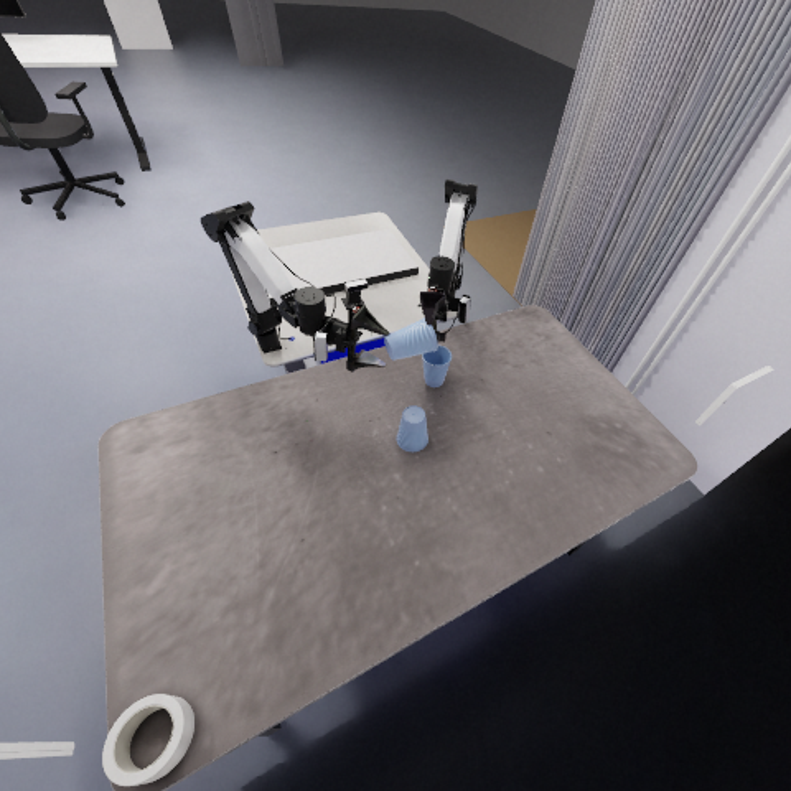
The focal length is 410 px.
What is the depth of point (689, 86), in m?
1.442
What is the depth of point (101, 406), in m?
1.911
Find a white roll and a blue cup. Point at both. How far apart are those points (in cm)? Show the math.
White roll: at (185, 724), depth ~ 64.3 cm
Blue cup: at (409, 442), depth ~ 102.4 cm
Difference in the image plane ~ 51.0 cm
Depth difference = 102.4 - 64.3 = 38.1 cm
Distance = sqrt(difference in the image plane**2 + depth difference**2) = sqrt(51.0**2 + 38.1**2) = 63.7 cm
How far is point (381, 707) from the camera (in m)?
1.305
